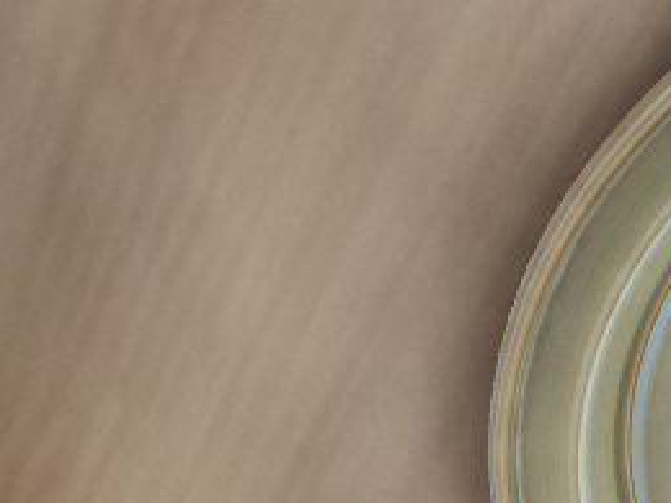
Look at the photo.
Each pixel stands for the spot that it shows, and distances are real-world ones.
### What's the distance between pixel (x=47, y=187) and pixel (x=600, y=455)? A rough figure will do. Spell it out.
nine centimetres

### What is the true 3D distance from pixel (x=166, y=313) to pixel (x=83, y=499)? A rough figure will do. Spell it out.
four centimetres

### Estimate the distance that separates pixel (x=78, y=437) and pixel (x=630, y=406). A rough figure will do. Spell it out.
nine centimetres

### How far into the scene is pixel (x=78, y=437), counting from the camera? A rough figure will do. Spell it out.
twenty-three centimetres

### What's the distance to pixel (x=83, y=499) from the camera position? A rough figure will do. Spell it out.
twenty-four centimetres

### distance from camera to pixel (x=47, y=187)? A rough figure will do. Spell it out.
twenty-one centimetres

